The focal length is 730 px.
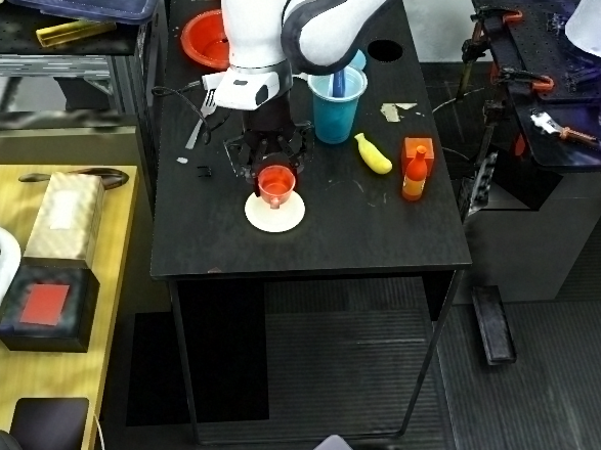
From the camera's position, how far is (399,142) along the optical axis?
4.276 feet

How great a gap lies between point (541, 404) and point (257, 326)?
28.85 inches

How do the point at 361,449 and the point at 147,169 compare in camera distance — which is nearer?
the point at 147,169

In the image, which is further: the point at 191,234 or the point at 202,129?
the point at 202,129

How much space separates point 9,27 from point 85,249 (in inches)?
21.56

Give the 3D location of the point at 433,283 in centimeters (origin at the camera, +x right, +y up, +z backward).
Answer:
(24.0, -10.6, -132.3)

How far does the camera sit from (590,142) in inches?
50.36

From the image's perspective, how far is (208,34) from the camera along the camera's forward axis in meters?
1.445

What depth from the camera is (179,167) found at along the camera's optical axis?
4.099 ft

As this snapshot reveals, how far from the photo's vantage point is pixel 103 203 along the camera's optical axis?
1160mm

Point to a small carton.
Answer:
[50,236]

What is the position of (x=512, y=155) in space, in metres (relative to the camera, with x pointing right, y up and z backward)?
(0.489, 0.160, -1.683)

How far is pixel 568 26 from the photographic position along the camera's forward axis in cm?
140.8

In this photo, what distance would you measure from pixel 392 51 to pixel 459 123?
86.9 cm

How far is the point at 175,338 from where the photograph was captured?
6.182 ft

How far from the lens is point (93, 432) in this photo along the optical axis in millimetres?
946

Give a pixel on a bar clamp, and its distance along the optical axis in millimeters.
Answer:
(479, 47), 1544 millimeters

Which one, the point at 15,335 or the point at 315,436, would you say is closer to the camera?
the point at 15,335

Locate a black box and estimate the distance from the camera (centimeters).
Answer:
(66, 297), 100.2 centimeters

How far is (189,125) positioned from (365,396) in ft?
2.815

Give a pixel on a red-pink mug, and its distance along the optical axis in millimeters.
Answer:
(273, 194), 1131 millimeters
